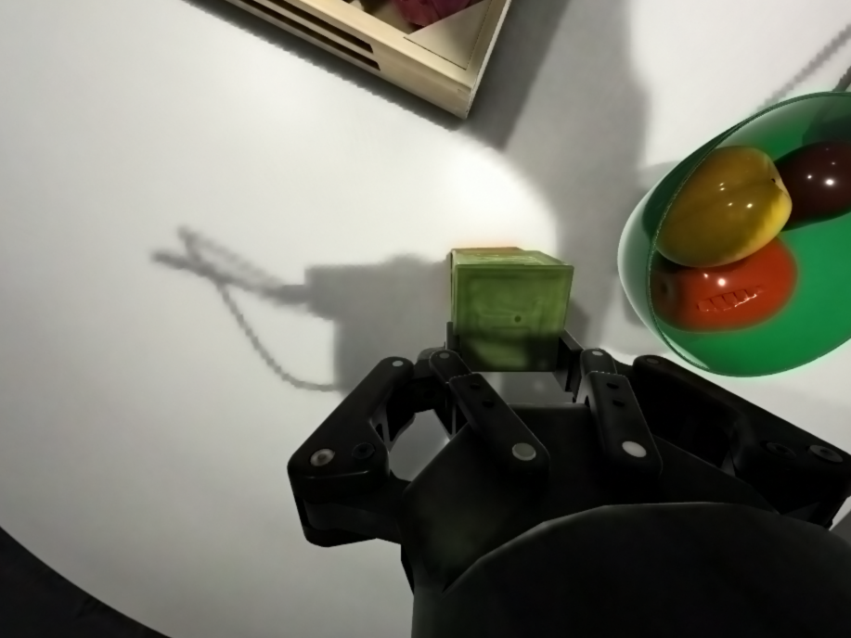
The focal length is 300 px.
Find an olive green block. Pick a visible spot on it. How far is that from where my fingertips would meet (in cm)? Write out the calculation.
Where the fingertips would meet: pixel (502, 335), depth ≈ 17.0 cm
Olive green block: pixel (500, 289), depth ≈ 14.0 cm
Ahead = object depth - fingertip depth = 14.0 - 17.0 = -3.0 cm
Right of the fingertips ≈ -0.5 cm
Down from the fingertips ≈ -2.2 cm
Distance = √(ahead² + right² + down²) = √((-3.0)² + (-0.5)² + (-2.2)²) = 3.8 cm
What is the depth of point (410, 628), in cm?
40.0
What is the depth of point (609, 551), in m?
0.035
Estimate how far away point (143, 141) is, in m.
0.221
